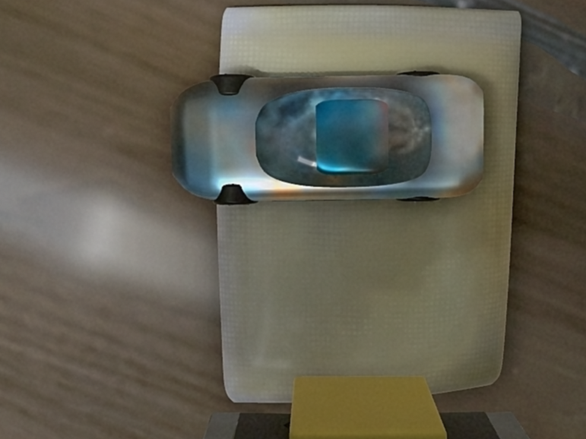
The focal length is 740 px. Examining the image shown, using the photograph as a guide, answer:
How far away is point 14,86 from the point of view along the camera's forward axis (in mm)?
200

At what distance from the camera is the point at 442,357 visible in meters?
0.194

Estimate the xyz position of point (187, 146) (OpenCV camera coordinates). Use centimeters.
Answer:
(-2.6, -1.8, 18.1)

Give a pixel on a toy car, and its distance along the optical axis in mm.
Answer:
(254, 162), 178 mm

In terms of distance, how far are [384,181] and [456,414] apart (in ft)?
0.209

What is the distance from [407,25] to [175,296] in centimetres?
9.7

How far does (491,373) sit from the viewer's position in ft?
0.655

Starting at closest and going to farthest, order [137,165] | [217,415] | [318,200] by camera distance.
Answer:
1. [217,415]
2. [318,200]
3. [137,165]

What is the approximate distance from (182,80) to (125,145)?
0.024m

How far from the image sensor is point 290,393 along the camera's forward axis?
19.5 cm

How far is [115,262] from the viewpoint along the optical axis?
0.207 m

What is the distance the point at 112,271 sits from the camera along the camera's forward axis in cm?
20.8

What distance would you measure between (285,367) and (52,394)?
7.2cm

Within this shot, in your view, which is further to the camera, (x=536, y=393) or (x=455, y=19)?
(x=536, y=393)

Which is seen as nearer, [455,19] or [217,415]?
[217,415]

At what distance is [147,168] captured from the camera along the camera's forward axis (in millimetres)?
203

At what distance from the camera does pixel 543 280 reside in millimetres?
205

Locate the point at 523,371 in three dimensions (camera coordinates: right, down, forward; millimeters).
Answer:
(67, 44, 210)
